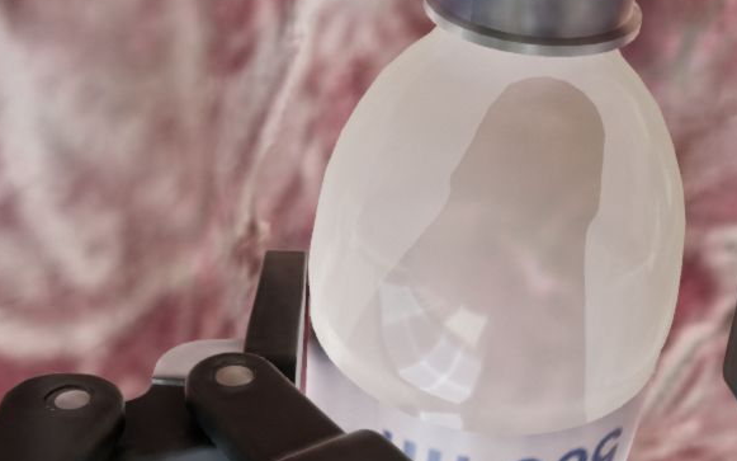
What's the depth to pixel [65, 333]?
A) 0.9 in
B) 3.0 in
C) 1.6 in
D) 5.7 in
D
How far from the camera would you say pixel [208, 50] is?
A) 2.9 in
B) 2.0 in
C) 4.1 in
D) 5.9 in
D
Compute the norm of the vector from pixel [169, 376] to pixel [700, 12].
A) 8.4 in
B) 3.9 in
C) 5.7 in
B
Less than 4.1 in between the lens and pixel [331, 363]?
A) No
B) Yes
A
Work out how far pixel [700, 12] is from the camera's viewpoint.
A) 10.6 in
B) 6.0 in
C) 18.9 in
B
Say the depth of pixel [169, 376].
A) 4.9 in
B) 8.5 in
A
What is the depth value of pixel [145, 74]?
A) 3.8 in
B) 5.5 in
B
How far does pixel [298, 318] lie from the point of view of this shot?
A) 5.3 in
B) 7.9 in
A
